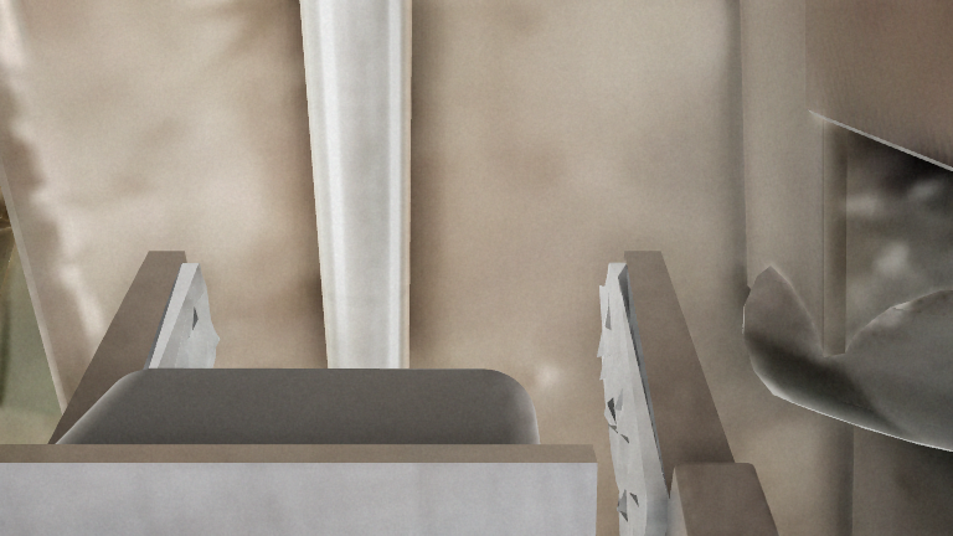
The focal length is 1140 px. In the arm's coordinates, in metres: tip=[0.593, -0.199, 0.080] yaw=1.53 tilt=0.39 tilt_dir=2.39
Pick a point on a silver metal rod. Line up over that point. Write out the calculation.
Silver metal rod: pixel (353, 151)
Spot straight below the gripper: (392, 282)
Offset right in the picture ≈ -0.005 m
Offset up in the picture ≈ 0.019 m
Picture right, in the arm's axes = (cos(yaw), sin(yaw)) = (cos(1.53), sin(1.53)) = (0.041, 0.999)
Picture up, in the arm's axes = (-sin(yaw), cos(yaw)) = (-0.999, 0.041)
Move = offset right · picture right + offset up · picture up = -0.005 · (0.041, 0.999) + 0.019 · (-0.999, 0.041) = (-0.019, -0.004) m
Target = tip + move = (0.593, -0.199) + (-0.019, -0.004) = (0.574, -0.203) m
Distance to move = √((-0.019)² + (-0.004)²) = 0.019 m
Already lined up (within 0.02 m)? 0.019 < 0.02, so yes
